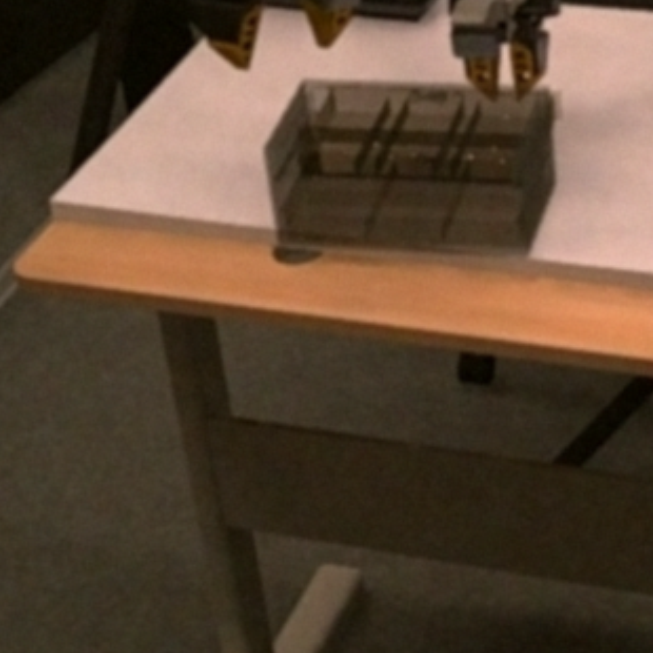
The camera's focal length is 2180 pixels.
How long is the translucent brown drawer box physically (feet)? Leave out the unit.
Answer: 0.9
